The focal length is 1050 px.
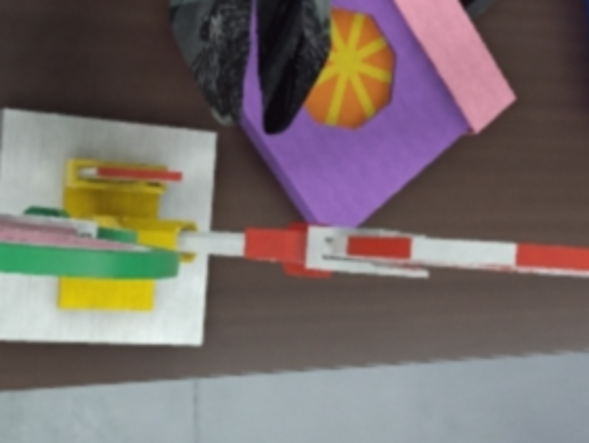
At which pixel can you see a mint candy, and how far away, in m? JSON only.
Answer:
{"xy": [587, 265], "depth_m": 0.337}

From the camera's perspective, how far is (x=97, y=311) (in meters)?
0.514

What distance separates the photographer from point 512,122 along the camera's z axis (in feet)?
2.151

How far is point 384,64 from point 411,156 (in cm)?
5.4

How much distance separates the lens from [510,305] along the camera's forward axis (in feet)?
2.156

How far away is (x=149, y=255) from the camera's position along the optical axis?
284mm

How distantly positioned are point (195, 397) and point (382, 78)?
1012 millimetres

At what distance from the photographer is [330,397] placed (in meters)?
1.635

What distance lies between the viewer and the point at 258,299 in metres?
0.579

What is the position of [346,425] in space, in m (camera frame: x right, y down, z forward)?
(0.082, 0.318, 1.649)

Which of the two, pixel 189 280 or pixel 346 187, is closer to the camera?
pixel 189 280

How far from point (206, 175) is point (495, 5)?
225 millimetres

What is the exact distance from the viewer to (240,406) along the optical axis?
156.5 cm

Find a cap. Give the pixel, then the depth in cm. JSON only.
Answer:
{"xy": [445, 36], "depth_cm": 60.5}

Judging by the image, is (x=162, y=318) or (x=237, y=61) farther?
(x=162, y=318)

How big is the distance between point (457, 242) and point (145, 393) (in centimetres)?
120.8

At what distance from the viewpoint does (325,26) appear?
1.608 ft

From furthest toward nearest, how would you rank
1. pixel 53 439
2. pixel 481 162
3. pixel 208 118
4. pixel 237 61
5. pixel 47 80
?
pixel 53 439, pixel 481 162, pixel 208 118, pixel 47 80, pixel 237 61

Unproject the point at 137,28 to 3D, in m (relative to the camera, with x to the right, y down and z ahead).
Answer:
(-0.082, -0.100, 0.545)
